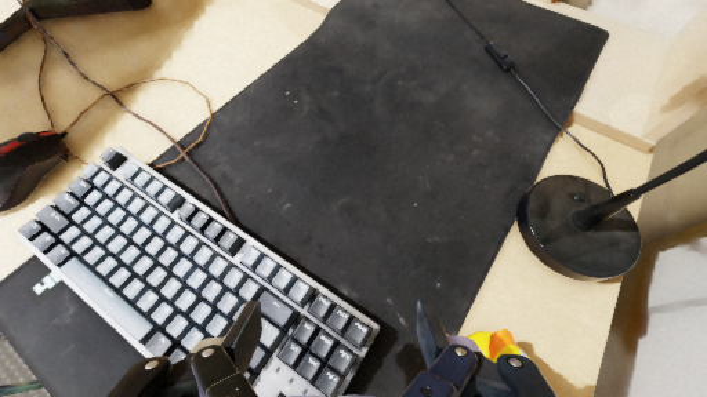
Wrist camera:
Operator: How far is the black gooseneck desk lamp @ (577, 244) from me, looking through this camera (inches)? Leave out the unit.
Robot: 11.8
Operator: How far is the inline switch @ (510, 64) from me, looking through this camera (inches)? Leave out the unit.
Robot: 16.3
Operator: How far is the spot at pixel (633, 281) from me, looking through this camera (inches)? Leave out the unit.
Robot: 30.8
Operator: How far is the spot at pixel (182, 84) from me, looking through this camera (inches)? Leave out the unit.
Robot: 17.2
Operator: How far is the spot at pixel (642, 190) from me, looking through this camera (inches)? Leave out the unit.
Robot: 9.8
